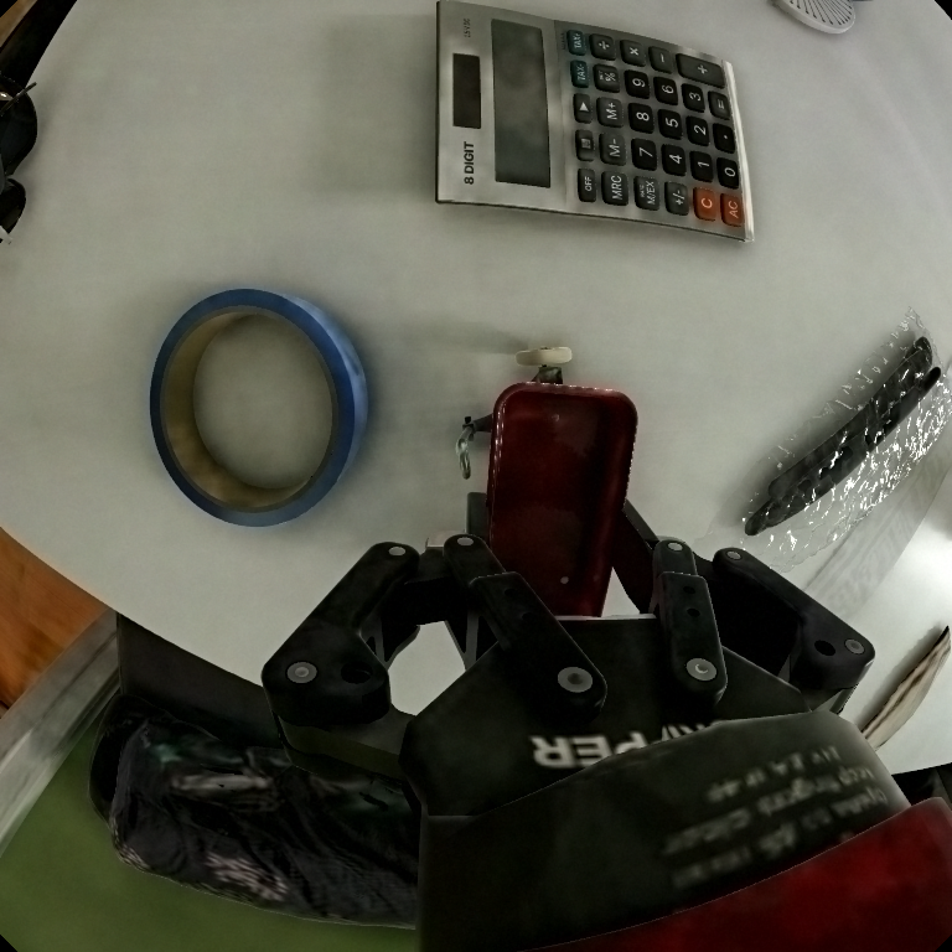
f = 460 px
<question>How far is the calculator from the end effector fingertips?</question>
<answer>162 mm.</answer>
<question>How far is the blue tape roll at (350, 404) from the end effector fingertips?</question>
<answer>84 mm.</answer>
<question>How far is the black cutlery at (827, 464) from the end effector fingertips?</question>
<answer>151 mm.</answer>
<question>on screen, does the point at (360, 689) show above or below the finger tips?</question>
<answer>Below.</answer>
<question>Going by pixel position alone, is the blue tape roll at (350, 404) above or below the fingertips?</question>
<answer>Above.</answer>
